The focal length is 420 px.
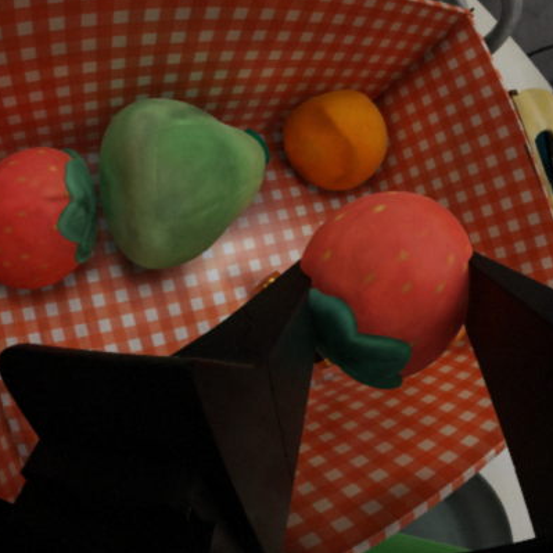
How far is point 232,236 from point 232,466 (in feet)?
0.50

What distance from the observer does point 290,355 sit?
7.6 centimetres

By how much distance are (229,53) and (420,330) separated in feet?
0.40

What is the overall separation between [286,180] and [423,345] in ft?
0.45

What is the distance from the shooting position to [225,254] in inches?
7.49

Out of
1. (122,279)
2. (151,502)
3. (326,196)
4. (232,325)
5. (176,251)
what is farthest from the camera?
(326,196)

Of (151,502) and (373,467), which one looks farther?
(373,467)

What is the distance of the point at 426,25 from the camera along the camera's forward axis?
157 millimetres

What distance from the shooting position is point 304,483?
0.12 m

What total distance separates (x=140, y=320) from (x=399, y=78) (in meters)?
0.17

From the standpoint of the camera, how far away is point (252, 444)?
0.06m

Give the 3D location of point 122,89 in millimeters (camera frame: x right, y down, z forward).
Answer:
(-61, -69, 141)

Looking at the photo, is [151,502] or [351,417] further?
[351,417]

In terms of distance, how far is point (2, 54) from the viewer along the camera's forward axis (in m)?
0.10

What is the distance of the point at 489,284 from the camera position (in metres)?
0.08

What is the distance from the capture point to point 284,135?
20.1 centimetres

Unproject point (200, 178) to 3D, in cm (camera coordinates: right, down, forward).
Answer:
(-2.6, -3.2, 13.4)
